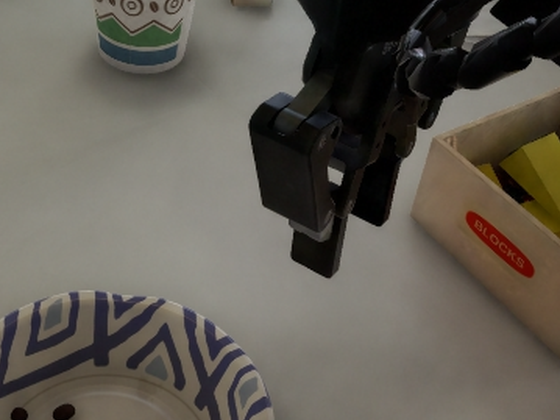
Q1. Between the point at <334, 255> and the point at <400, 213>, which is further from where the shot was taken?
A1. Farther: the point at <400, 213>

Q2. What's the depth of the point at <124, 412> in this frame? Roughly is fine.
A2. Close to 51 cm.

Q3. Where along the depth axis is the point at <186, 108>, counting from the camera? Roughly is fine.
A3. Depth: 69 cm.

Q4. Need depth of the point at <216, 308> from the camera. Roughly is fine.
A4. I'd estimate 57 cm.

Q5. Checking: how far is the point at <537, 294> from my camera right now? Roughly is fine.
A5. Estimated at 57 cm.

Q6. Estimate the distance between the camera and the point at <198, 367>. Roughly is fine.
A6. 51 cm.

